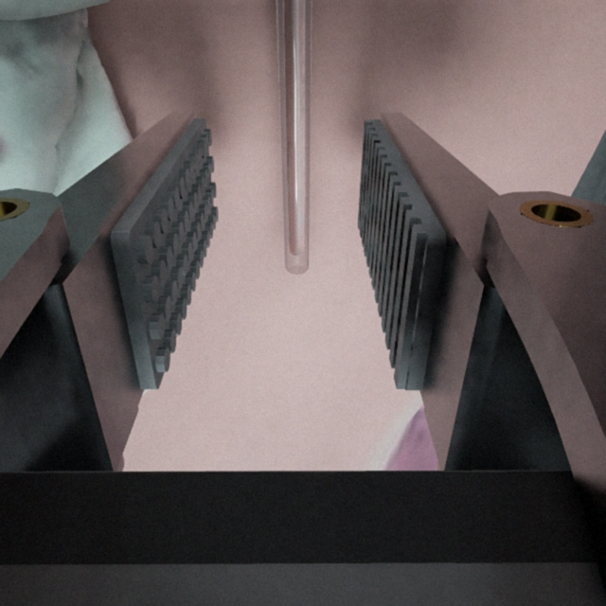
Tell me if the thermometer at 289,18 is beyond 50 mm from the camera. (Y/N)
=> Y
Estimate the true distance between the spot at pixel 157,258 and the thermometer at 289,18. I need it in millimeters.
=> 74 mm
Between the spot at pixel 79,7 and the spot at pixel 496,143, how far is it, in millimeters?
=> 99 mm
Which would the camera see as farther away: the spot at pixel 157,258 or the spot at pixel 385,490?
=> the spot at pixel 157,258
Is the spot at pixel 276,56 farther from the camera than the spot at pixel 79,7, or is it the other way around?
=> the spot at pixel 276,56
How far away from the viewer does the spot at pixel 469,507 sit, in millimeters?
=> 25 mm
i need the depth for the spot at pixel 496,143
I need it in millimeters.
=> 135 mm
